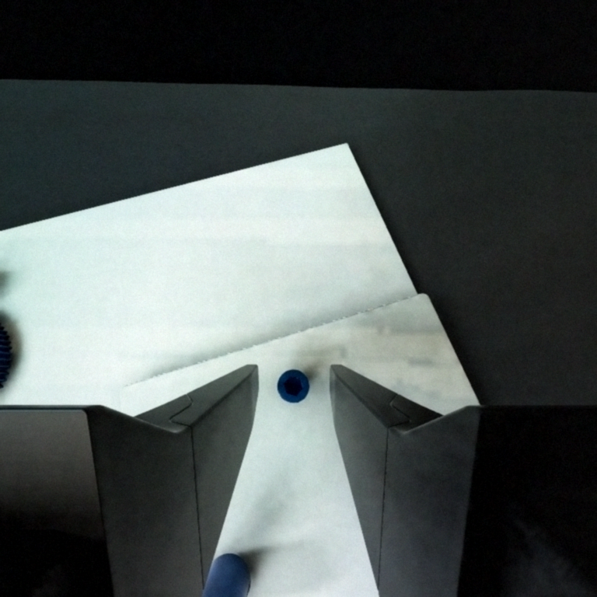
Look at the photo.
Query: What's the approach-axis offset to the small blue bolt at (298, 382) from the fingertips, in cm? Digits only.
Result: 1.0
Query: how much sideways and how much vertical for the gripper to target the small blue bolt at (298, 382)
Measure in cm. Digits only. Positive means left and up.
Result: -0.1, -0.6
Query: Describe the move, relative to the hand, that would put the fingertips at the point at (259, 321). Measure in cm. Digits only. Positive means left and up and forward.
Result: 1.9, 1.0, 4.6
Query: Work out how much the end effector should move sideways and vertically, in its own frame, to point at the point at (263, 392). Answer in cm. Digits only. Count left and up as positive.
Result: 1.4, -1.5
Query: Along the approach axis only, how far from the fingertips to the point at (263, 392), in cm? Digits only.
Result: 1.7
